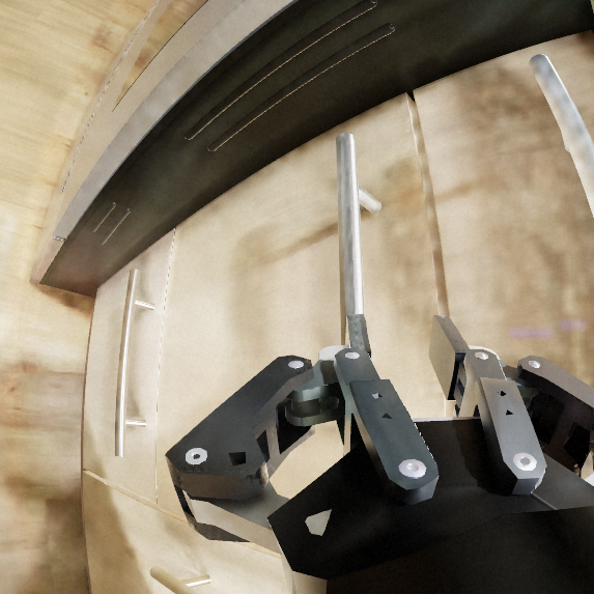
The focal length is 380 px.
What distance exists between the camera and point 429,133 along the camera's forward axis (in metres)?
0.217

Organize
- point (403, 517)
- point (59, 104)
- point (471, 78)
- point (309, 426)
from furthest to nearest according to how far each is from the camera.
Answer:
point (59, 104) → point (471, 78) → point (309, 426) → point (403, 517)

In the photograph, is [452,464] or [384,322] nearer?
[452,464]

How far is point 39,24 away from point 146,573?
1.133 metres

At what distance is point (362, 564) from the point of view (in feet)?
0.182

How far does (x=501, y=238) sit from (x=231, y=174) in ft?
0.843

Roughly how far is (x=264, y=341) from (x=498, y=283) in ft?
0.530

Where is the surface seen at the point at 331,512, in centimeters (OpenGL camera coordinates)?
(0.6, -4.4, -6.9)

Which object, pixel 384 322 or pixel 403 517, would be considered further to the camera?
pixel 384 322

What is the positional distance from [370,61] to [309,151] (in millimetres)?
90

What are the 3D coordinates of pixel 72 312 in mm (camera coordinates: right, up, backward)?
(-429, -20, -642)

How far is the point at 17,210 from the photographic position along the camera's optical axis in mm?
586

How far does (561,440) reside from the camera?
0.314ft

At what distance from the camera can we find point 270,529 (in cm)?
6.9

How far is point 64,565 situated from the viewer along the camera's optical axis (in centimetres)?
48.2

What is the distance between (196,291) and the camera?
1.160 ft

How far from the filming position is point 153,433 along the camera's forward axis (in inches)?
14.07
